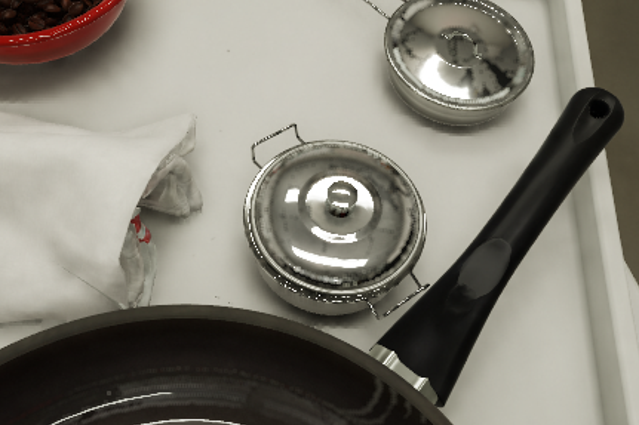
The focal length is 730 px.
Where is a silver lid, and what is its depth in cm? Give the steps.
Location: (361, 212)
Edges: (249, 217), (423, 217)
Apparent size = 423 - 249 = 174 px
Actual size ≈ 9.5 cm
Depth = focal length × actual size / apparent size = 730 × 9.5 / 174 = 39.9 cm
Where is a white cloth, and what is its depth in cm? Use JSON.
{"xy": [31, 196], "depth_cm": 36.5}
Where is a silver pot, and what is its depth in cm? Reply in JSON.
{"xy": [323, 304], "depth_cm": 38.6}
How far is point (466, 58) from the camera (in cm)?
46.6
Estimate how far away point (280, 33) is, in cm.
49.6
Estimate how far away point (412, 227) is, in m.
0.388
